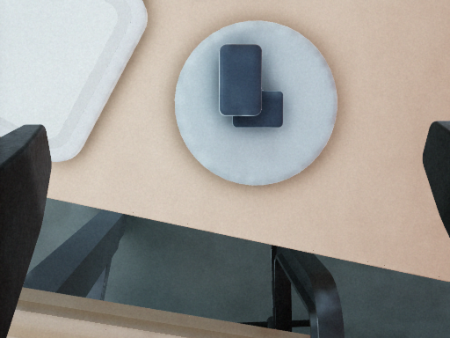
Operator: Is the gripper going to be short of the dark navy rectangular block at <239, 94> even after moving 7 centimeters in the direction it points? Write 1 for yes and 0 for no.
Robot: 1
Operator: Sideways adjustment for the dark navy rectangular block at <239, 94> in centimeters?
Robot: right by 1.0
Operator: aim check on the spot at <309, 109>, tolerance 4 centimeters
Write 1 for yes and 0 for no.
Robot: 0
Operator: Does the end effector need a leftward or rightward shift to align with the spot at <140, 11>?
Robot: left
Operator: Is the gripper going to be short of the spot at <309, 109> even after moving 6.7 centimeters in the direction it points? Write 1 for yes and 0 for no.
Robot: 1
